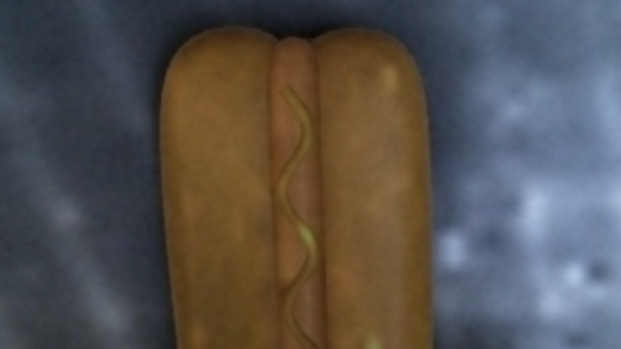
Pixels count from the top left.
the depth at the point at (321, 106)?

About 0.131m.

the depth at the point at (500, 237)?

About 0.155m.

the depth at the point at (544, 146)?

About 0.150m.

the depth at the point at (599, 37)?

About 0.145m.

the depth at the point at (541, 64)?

About 0.147m.

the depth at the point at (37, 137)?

About 0.160m.

